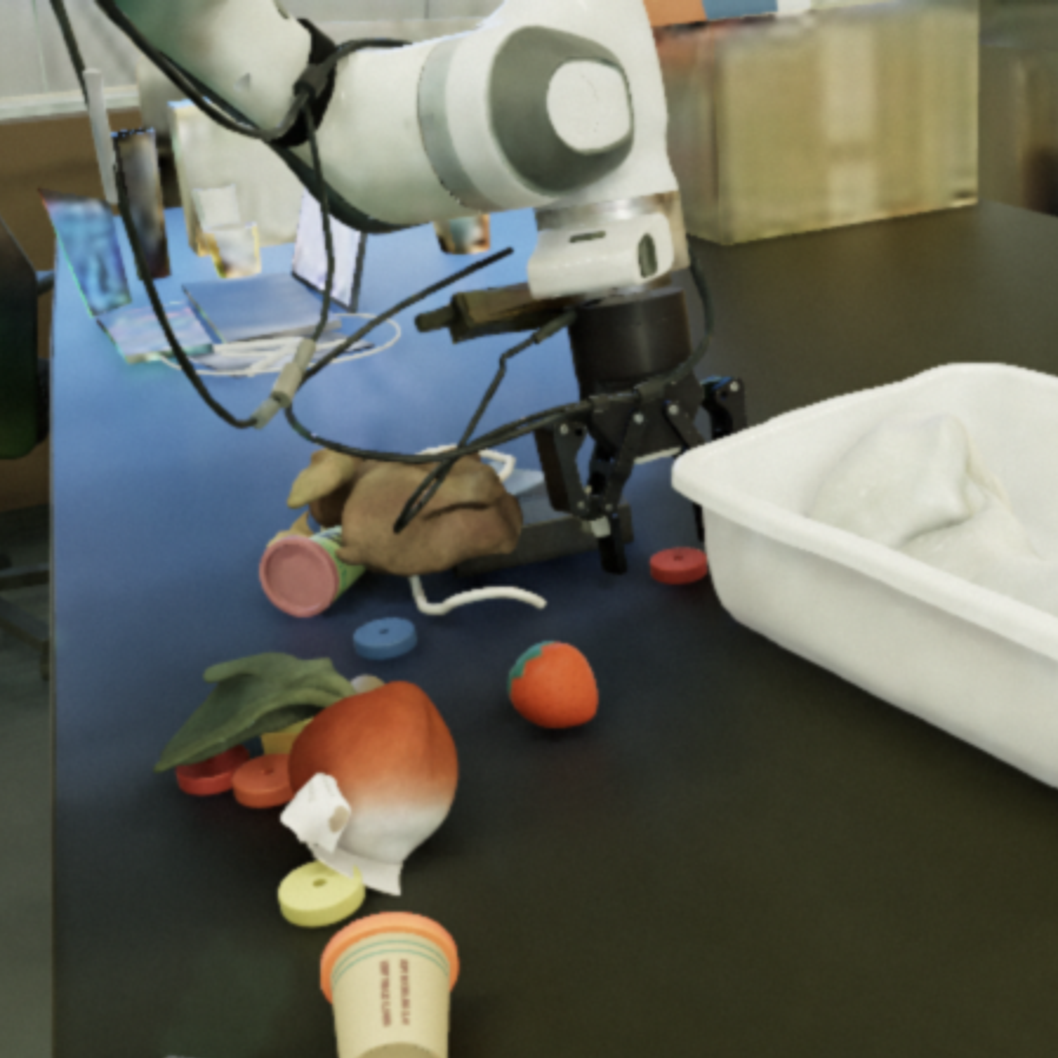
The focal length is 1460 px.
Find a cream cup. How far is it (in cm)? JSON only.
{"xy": [399, 995], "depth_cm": 53.0}
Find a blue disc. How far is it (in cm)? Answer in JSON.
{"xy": [397, 635], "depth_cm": 87.2}
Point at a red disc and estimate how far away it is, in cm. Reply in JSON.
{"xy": [670, 564], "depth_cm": 93.7}
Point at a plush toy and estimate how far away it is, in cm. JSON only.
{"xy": [349, 769], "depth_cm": 65.4}
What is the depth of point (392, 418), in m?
1.300
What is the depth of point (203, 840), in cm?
70.6
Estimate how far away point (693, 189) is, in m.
1.904
